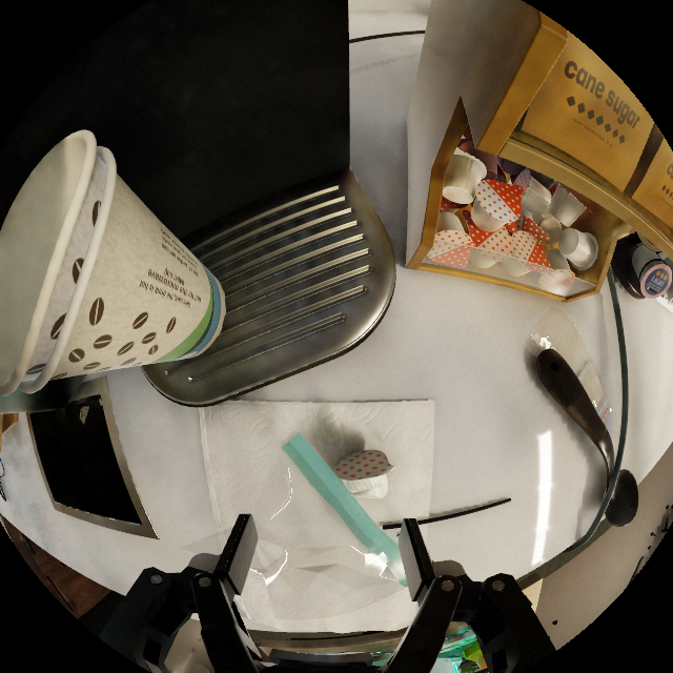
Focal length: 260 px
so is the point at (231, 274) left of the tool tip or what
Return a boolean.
true
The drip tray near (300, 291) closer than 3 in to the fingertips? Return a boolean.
false
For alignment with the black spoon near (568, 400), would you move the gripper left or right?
right
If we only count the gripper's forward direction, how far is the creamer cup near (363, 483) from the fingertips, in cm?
3.8 cm
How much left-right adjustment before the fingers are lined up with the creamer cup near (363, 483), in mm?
21 mm right
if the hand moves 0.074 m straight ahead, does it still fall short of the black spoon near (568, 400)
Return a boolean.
false
